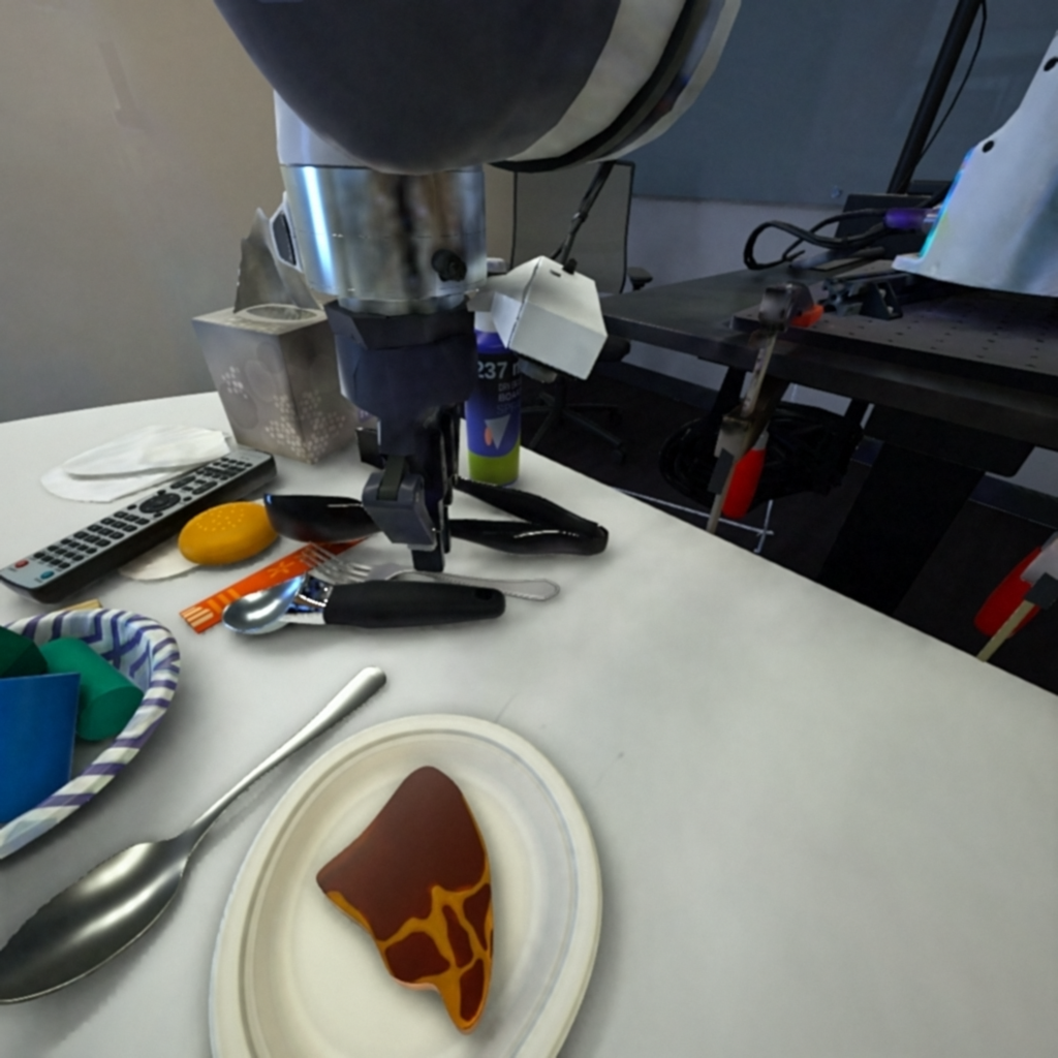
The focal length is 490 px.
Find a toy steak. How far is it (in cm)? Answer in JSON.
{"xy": [437, 862], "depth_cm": 20.7}
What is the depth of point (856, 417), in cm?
43.5
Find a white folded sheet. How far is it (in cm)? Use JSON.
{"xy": [155, 456], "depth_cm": 48.8}
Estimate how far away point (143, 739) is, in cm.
22.7
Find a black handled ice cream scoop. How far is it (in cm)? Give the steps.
Pixel: (332, 599)
Endpoints: (228, 604), (503, 593)
Apparent size = sqrt((503 - 228)^2 + (604 - 593)^2) = 275 px
Physical size ≈ 18.5 cm
Distance from the camera = focal length * physical size / apparent size = 490 * 18.5 / 275 = 33.0 cm
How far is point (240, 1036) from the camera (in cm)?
16.2
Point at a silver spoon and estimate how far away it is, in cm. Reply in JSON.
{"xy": [153, 876], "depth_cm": 21.0}
